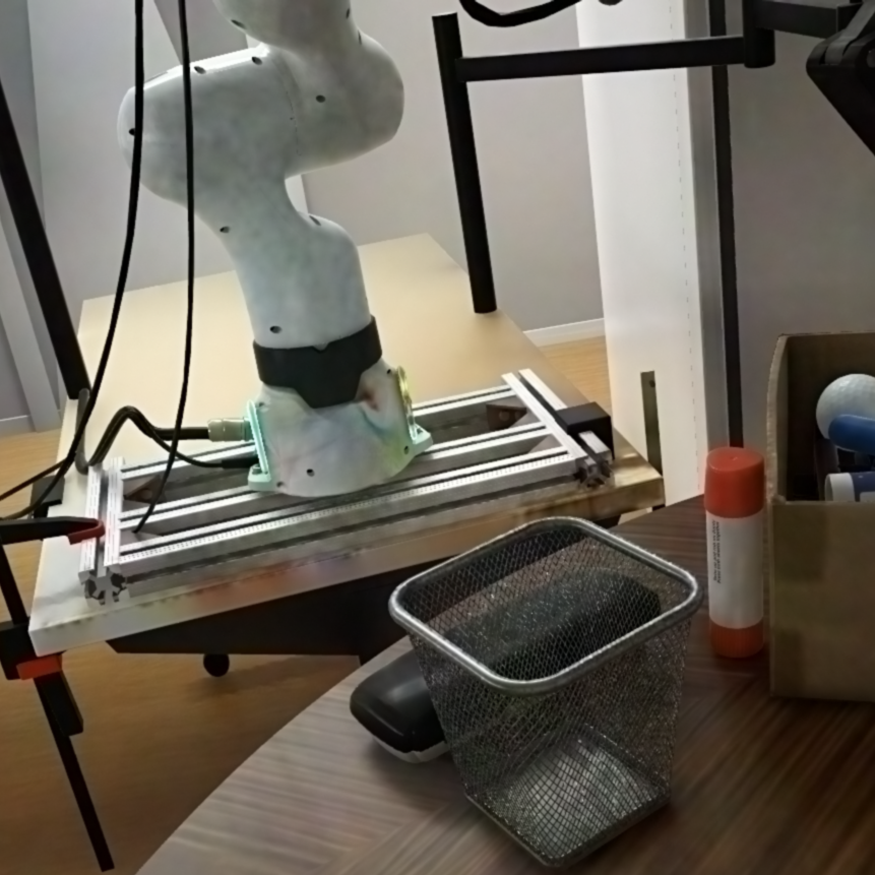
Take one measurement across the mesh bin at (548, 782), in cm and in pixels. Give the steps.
Physical size ≈ 13.3 cm
Opposite edges: (517, 527), (637, 822)
Apparent size = √((637 - 517)² + (822 - 527)²) = 318 px
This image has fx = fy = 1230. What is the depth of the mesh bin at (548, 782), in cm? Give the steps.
Depth = focal length · physical size / apparent size = 1230 · 13.3 / 318 = 51.4 cm
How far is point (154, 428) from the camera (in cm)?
124.4
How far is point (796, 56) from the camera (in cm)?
181.5
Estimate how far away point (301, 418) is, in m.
1.129
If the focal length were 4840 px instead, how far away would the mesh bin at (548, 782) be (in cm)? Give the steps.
Depth = focal length · physical size / apparent size = 4840 · 13.3 / 318 = 202.4 cm
